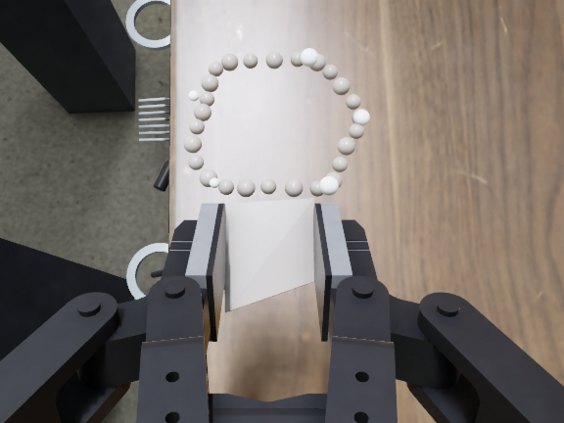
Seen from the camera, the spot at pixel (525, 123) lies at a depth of 29 cm.
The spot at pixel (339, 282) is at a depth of 14 cm.
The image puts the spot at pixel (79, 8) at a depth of 86 cm.
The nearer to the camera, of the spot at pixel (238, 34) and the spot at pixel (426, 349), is the spot at pixel (426, 349).
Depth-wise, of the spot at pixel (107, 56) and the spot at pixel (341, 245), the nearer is the spot at pixel (341, 245).
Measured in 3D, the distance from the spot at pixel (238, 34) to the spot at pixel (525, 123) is 15 cm.
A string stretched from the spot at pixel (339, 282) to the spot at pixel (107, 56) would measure 97 cm.
